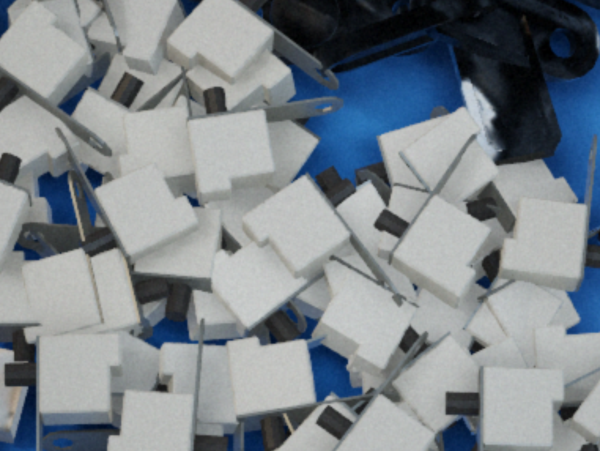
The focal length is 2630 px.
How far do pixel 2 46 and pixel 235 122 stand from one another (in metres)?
0.057

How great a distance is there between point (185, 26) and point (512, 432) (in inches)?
4.80

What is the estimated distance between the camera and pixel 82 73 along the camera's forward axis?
615 millimetres

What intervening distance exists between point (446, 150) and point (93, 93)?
8.3 centimetres

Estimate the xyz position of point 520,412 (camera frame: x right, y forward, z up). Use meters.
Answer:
(0.049, 0.580, -0.041)

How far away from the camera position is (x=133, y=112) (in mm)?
610

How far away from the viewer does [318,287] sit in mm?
600

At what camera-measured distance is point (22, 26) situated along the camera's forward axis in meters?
0.609

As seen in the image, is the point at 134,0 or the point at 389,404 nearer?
the point at 389,404

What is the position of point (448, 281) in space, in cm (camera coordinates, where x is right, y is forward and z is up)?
(3.3, 59.0, -1.3)

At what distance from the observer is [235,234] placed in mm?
600

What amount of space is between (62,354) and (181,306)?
3.0 cm

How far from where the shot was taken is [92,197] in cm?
59.9

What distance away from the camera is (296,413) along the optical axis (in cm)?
58.8

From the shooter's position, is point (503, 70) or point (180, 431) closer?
point (180, 431)

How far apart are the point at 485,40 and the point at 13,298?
0.125 m

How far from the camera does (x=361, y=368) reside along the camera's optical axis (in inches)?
23.35

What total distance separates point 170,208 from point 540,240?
3.31 inches

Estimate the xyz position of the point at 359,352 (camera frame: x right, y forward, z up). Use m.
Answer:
(0.013, 0.589, -0.028)

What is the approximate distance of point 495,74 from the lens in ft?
2.021
